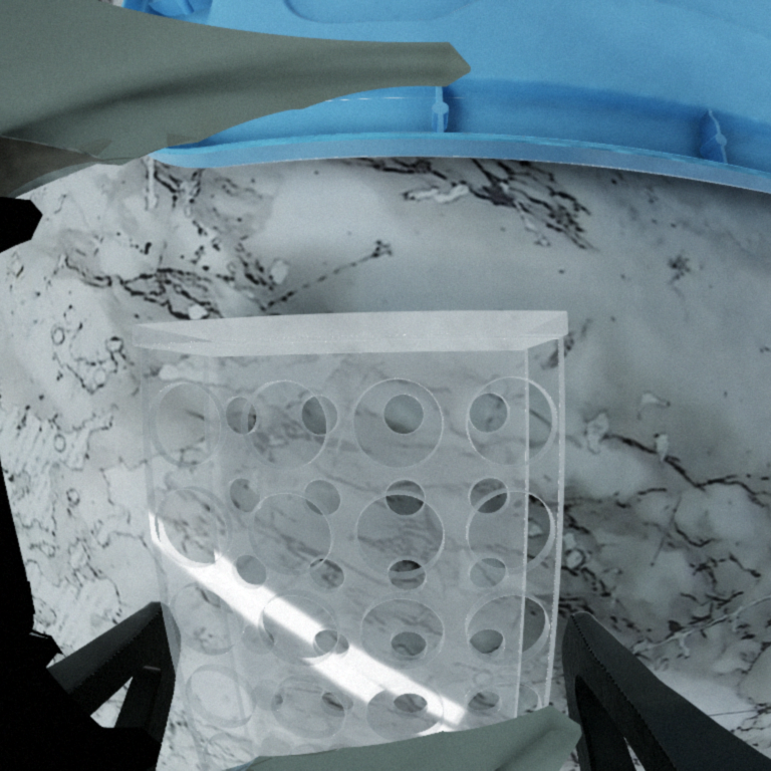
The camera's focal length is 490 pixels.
The point at 739,20, left or right of the fingertips, and how much? Answer in cm. Round it. Answer: right by 12
So is the clear test tube rack near 339,374 closer to the fingertips, or the point at 707,511? Answer: clear test tube rack near 339,374
fingers to the point at 122,579 how far
Answer in cm. Round it. Just the number. Answer: 7
Need the vertical delta between the gripper's pointing axis and the point at 739,20 in gripper coordinates. Answer in cm. Round it. Answer: up by 16
